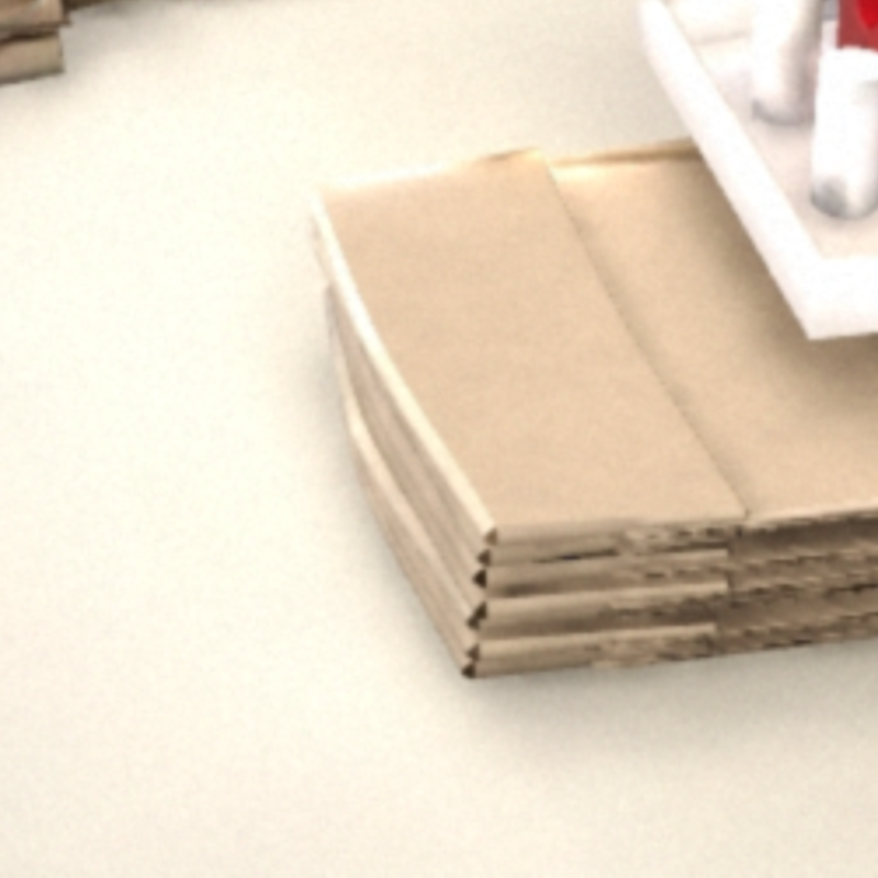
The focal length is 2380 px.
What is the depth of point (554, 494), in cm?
102.4
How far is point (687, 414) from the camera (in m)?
1.094
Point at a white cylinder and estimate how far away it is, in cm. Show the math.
Position in the image: (848, 106)
Opposite edges: (845, 219), (856, 49)
Size in the image = √((856 − 845)² + (219 − 49)²) = 170 px
Physical size ≈ 8.4 cm
Depth = focal length × physical size / size in the image = 2380 × 8.4 / 170 = 117.6 cm
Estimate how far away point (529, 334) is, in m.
1.140
